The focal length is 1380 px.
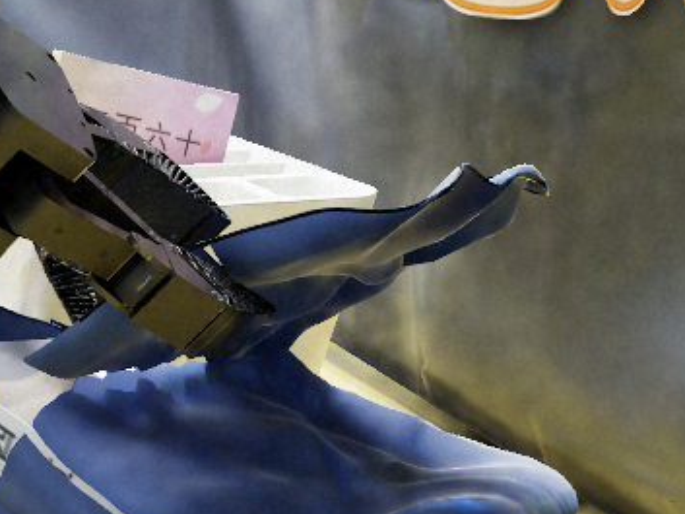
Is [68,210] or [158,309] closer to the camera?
[68,210]

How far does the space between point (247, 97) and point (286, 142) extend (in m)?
0.072

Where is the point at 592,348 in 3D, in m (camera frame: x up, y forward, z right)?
(-0.063, 0.959, 0.173)

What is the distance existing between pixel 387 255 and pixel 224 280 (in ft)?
0.298

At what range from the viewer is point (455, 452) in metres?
0.772

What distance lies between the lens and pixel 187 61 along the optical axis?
1501 millimetres

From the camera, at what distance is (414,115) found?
3.737 feet

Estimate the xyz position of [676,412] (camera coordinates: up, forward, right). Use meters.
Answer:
(-0.100, 0.890, 0.214)

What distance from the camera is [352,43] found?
120.8cm

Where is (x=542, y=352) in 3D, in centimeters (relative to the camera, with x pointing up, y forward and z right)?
(-7.0, 101.1, 14.6)

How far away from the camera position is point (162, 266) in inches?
20.38

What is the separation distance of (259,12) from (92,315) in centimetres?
84.4

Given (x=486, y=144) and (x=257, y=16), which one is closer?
(x=486, y=144)

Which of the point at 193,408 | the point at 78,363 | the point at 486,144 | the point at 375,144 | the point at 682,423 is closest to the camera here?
the point at 78,363

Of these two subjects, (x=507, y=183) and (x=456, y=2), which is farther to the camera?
(x=456, y=2)

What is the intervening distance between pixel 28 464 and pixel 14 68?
185 millimetres

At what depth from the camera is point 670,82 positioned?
0.891 metres

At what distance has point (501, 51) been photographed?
99.9 centimetres

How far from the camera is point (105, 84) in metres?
1.112

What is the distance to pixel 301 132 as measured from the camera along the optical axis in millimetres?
1366

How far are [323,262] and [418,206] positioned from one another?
4.6 cm

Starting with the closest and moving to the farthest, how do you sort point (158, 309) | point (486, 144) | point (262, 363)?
point (158, 309), point (262, 363), point (486, 144)

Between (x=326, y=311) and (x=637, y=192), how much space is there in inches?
10.09
